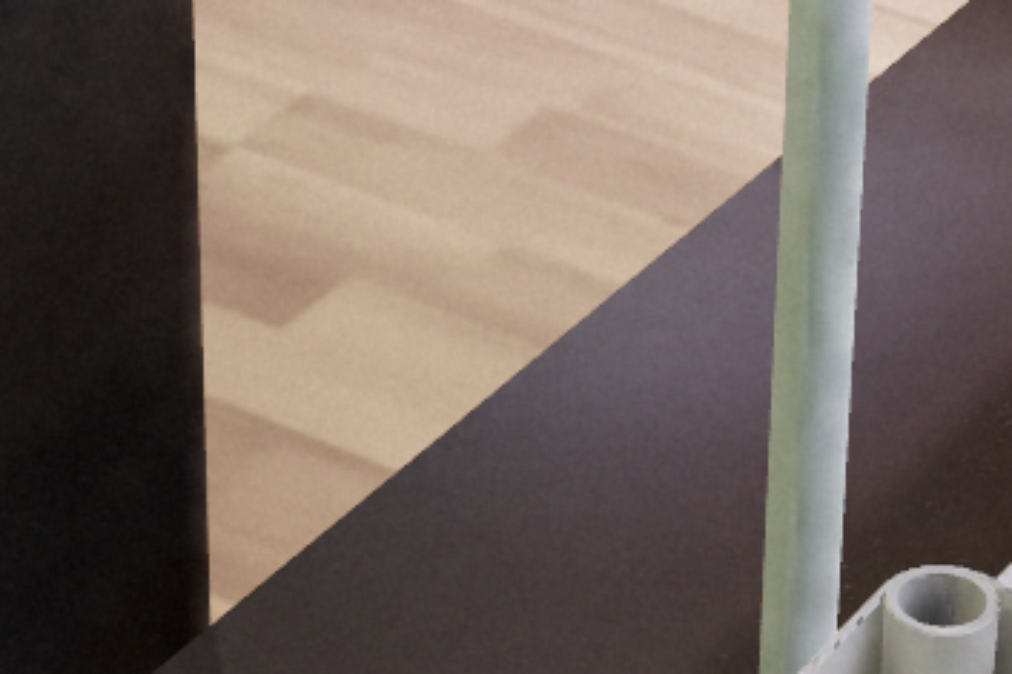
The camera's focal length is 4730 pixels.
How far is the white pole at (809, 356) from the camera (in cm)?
73.7
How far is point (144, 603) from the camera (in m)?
1.038
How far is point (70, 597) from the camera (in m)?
1.009
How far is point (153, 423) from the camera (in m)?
1.015
